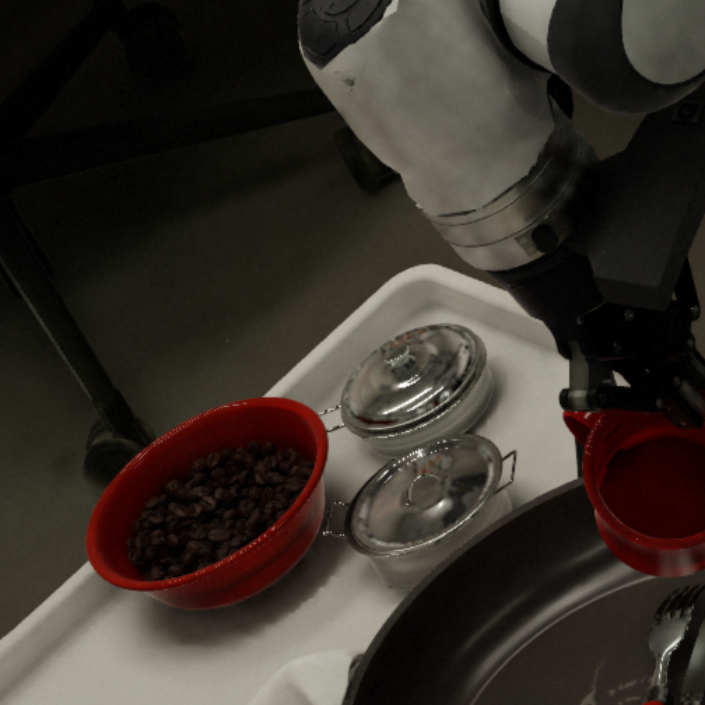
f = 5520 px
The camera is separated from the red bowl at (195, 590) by 3.3m.
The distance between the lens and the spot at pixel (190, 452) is 3.4m.
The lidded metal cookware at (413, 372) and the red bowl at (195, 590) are 0.2m apart.
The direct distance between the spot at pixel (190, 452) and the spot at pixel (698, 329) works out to 1.3m.
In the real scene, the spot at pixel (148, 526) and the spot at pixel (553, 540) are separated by 0.3m, point to point.
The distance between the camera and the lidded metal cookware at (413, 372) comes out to 3.4m.
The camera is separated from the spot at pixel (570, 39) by 2.7m.
